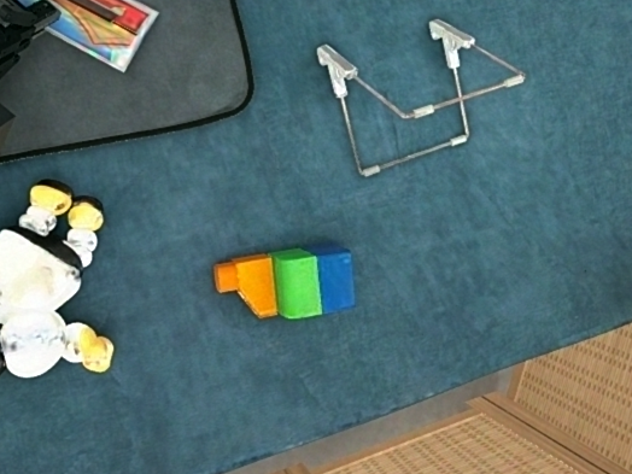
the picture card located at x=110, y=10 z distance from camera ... 77.6 centimeters
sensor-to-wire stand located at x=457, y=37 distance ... 86.4 centimeters
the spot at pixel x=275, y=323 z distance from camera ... 89.4 centimeters
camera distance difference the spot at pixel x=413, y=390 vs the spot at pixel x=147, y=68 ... 14.6 centimeters
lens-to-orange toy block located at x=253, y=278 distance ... 84.7 centimeters
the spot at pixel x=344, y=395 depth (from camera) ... 93.0 centimeters
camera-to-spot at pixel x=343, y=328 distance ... 91.9 centimeters
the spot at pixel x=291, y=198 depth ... 88.0 centimeters
